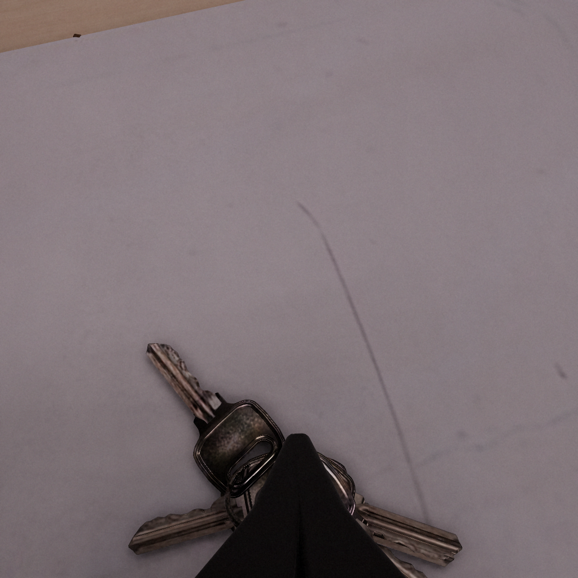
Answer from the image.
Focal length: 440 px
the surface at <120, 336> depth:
14.2 cm
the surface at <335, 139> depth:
17.0 cm
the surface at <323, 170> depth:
16.5 cm
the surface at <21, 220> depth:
15.9 cm
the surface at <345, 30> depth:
19.2 cm
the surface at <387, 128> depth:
17.2 cm
